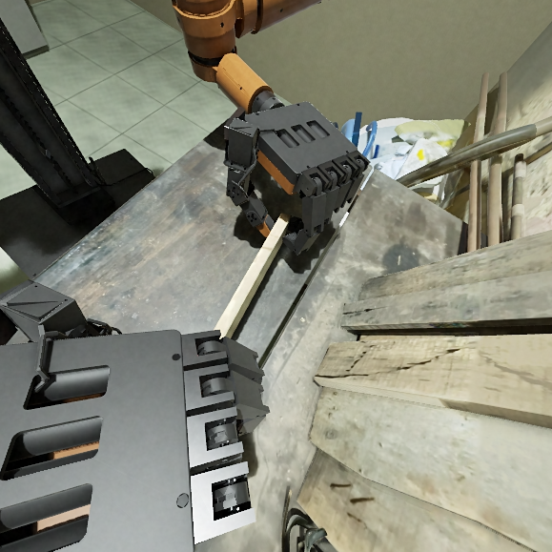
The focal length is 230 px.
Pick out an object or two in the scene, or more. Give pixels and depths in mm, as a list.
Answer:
- pole (504, 143): 690 mm
- brown pipes (492, 191): 690 mm

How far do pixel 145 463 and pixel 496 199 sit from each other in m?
0.92

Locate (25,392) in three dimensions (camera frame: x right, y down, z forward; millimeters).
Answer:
(-133, 64, 114)

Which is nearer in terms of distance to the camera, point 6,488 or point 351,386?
point 6,488

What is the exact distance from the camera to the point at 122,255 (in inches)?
15.33

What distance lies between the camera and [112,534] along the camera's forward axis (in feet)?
0.27

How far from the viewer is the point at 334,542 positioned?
8.12 inches

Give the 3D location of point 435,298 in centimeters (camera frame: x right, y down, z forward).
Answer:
(20.5, 3.5, 29.1)

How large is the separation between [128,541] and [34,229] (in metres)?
1.03

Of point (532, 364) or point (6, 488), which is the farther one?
point (532, 364)

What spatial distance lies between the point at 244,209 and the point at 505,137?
790 mm

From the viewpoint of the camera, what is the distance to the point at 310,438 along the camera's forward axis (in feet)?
0.98

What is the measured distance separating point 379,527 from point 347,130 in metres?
1.27

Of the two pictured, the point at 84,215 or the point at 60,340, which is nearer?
the point at 60,340

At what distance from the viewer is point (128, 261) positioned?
38.6 centimetres

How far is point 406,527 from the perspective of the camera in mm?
179

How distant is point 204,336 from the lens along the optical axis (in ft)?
0.54

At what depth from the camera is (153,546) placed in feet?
0.27
